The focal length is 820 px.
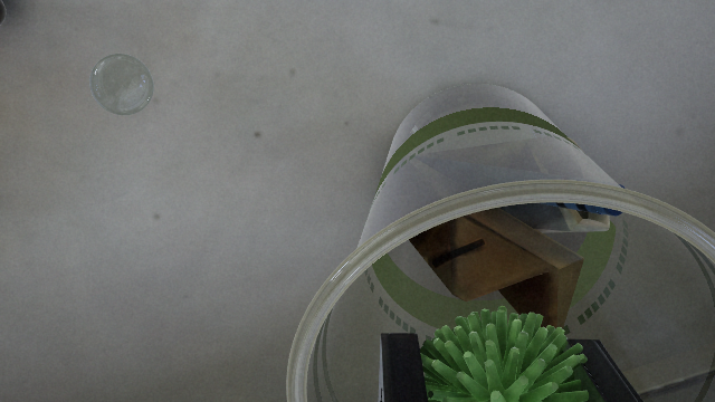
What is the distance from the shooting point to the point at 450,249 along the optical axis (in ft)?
0.70

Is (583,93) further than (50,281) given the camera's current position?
No

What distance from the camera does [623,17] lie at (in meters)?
0.24

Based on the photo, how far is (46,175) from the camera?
268mm

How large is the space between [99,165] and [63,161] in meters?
0.01

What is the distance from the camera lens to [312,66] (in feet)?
0.82

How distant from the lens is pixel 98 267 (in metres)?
0.28

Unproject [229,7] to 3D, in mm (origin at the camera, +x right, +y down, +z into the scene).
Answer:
(-38, -57, 241)

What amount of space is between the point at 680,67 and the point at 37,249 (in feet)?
0.71

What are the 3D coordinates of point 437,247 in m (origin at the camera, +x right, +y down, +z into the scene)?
(0.021, 0.012, 0.218)

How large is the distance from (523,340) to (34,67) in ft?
0.58

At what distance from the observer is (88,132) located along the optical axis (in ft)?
0.85

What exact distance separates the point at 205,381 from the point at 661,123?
185mm

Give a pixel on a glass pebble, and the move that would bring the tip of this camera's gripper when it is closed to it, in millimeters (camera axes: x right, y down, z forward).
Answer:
[120, 91], offset (-98, -70, 75)

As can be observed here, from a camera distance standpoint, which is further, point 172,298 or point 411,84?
point 172,298

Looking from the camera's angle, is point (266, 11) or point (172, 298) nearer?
point (266, 11)

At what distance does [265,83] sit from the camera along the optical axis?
25.2 cm

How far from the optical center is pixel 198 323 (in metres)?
0.29
